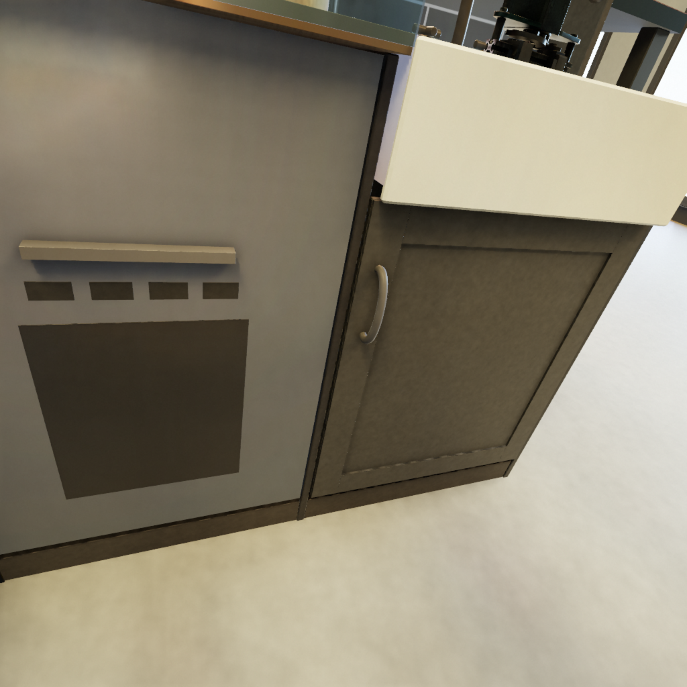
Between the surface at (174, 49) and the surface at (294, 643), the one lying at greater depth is the surface at (294, 643).
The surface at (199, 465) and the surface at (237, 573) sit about 153 millimetres from each other.
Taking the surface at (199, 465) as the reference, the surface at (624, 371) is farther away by 628 millimetres.
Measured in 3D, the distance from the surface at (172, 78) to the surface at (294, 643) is 518 millimetres.
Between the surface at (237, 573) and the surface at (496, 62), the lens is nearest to the surface at (496, 62).
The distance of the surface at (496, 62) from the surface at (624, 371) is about 1023 millimetres.
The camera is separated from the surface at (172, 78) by 258 millimetres.
